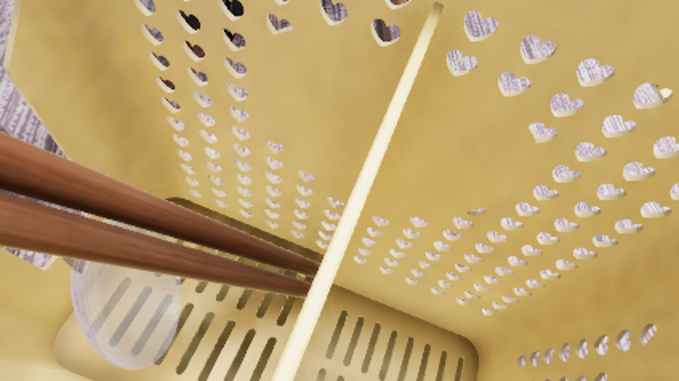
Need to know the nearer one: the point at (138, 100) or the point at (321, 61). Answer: The point at (321, 61).
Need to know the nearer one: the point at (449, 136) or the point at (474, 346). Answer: The point at (449, 136).
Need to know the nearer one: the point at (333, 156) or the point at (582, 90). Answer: The point at (582, 90).
